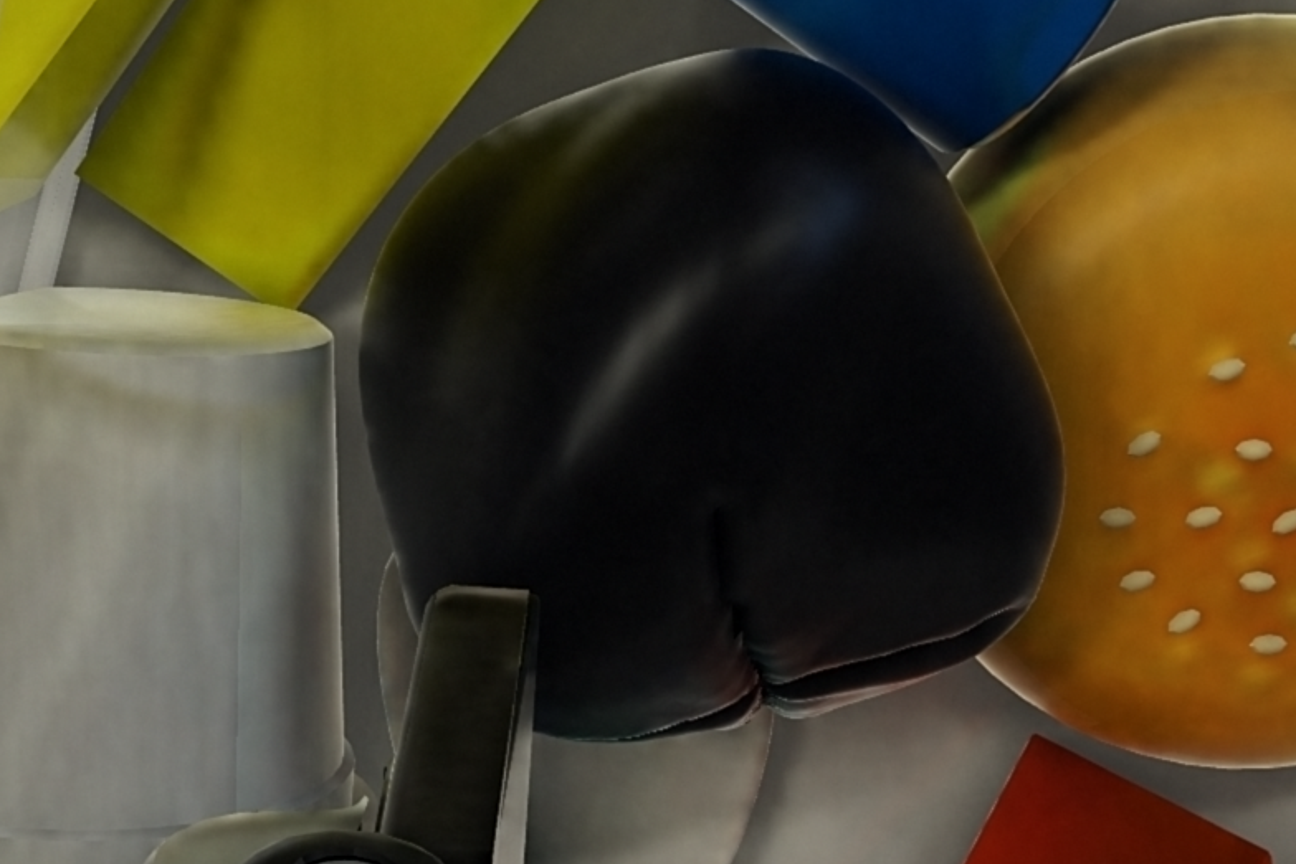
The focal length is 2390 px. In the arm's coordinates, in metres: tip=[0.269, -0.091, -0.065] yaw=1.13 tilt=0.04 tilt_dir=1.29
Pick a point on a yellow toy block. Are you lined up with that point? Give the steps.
Yellow toy block: pixel (271, 174)
Spot straight below the gripper: (917, 601)
Gap right in the picture: about -0.055 m
Gap up in the picture: about 0.022 m
Picture right, in the arm's axes = (cos(yaw), sin(yaw)) = (cos(1.13), sin(1.13)) = (0.427, 0.904)
Picture up, in the arm's axes = (-sin(yaw), cos(yaw)) = (-0.904, 0.427)
Move = gap right * picture right + gap up * picture up = -0.055 * (0.427, 0.904) + 0.022 * (-0.904, 0.427) = (-0.043, -0.040) m
Goal = tip + move = (0.269, -0.091) + (-0.043, -0.040) = (0.226, -0.131) m
Length of the move = sqrt((-0.043)^2 + (-0.040)^2) = 0.059 m
Lined up (within 0.02 m)? 0.059 >= 0.02, so no
